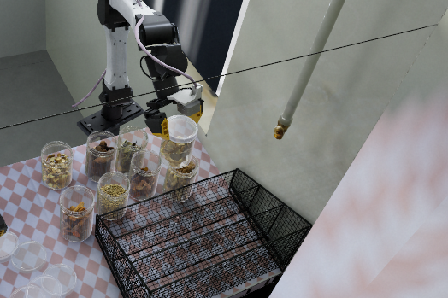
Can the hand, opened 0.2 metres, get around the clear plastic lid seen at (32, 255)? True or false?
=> True.
